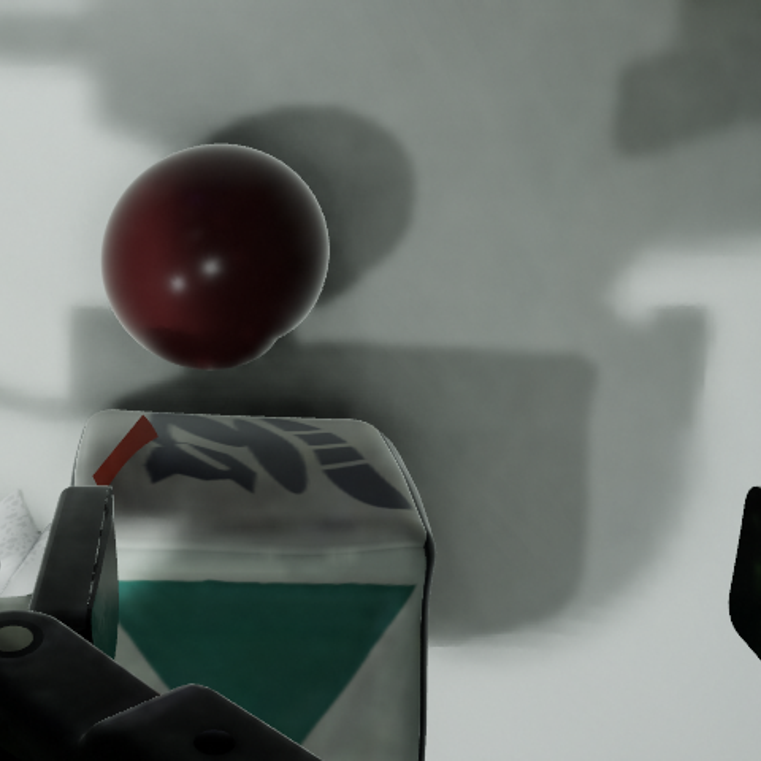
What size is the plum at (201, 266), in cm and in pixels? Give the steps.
Actual span ≈ 5.4 cm
Edge pixels: (131, 337), (296, 172)
Span in pixels = √((296 - 131)² + (337 - 172)²) = 233 px
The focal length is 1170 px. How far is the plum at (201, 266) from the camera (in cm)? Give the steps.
Depth = focal length × actual span / span in pixels = 1170 × 5.4 / 233 = 27.1 cm
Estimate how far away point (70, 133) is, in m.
0.294
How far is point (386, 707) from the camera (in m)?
0.258
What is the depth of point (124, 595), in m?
0.248
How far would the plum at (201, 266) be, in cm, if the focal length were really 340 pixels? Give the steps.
Depth = focal length × actual span / span in pixels = 340 × 5.4 / 233 = 7.9 cm
